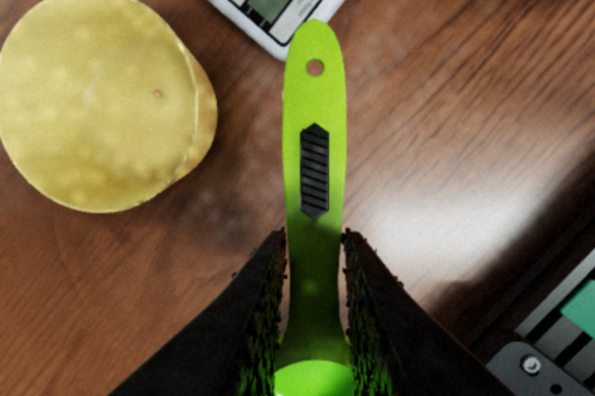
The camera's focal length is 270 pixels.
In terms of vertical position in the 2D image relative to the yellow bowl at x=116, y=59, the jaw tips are further down.
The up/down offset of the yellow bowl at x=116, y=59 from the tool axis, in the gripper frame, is 3.5 cm up.
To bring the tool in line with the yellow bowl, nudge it left.
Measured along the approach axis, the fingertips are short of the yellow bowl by 13.3 cm.
